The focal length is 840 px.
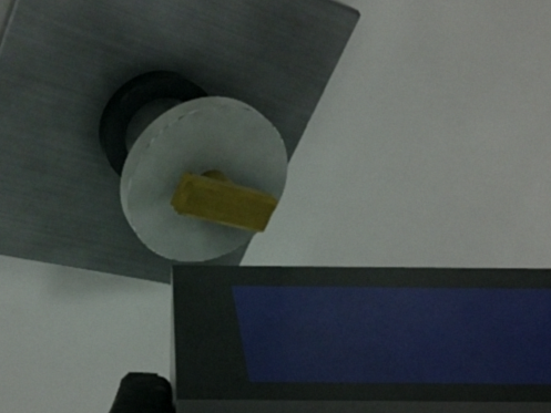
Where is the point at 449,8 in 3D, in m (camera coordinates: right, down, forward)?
(0.051, -0.059, 0.259)

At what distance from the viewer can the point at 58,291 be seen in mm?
240

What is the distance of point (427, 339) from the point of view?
0.115 meters

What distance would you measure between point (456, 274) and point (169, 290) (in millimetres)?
138

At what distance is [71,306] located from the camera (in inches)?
9.64

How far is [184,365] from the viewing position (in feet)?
0.341

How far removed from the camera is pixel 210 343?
4.32 inches

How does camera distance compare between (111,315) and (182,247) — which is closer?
(182,247)

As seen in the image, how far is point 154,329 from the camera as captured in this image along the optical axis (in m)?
0.264

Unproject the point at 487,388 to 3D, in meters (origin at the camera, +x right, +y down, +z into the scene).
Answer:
(0.025, 0.022, 0.105)

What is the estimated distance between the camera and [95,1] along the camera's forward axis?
0.177m

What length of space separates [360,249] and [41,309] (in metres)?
0.110

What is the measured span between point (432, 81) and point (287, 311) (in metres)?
0.166

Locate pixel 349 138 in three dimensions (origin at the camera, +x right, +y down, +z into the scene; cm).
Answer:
(2.2, -2.1, 26.5)

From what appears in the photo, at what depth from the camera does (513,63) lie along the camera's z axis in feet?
0.926

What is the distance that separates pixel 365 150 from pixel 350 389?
0.174 meters

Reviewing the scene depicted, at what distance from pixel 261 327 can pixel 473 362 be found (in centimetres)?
2.7

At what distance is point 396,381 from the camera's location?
10.5 centimetres

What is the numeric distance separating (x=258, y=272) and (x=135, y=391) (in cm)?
3.3
